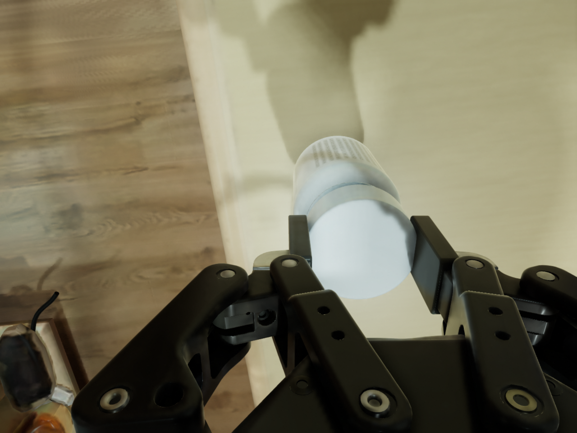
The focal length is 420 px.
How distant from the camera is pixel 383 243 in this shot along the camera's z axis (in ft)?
0.522

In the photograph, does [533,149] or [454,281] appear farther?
[533,149]

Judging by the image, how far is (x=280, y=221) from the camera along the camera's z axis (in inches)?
11.49

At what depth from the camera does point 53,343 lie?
3.740ft

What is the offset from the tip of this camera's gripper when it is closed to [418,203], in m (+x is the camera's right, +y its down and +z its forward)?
(0.061, -0.017, 0.114)

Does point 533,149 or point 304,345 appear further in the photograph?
point 533,149

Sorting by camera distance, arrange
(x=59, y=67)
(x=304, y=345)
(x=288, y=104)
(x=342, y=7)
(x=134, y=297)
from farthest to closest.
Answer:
(x=134, y=297) > (x=59, y=67) > (x=288, y=104) > (x=342, y=7) > (x=304, y=345)

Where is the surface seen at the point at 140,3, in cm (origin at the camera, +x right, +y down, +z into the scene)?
(-32.9, -47.3, 92.4)

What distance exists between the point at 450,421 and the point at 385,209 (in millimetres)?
87

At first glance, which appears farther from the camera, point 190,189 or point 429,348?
point 190,189

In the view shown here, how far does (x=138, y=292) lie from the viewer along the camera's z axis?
1.234 metres

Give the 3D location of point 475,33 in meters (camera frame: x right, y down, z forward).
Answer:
(0.109, -0.107, 0.243)

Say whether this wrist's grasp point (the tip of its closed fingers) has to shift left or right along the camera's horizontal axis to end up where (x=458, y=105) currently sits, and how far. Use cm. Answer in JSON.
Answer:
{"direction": "right", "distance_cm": 7.8}

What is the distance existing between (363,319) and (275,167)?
141mm

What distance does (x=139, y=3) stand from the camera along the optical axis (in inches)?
36.40

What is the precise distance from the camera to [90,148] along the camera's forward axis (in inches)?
41.63

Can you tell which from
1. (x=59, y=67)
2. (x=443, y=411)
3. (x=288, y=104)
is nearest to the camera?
(x=443, y=411)

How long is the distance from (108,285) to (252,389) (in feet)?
3.260

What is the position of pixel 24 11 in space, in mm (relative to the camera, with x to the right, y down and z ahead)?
(-590, -459, 930)

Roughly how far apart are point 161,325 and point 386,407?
5.4 centimetres

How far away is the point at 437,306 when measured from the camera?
0.139m

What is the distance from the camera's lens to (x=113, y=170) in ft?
3.547

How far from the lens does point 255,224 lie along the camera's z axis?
0.293 metres

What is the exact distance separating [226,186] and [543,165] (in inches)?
8.33

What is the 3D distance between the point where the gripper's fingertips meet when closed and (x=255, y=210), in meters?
0.127

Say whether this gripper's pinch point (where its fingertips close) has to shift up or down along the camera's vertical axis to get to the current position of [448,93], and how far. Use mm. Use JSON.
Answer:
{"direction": "up", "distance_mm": 84}

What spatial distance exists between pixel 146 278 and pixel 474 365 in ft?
4.022
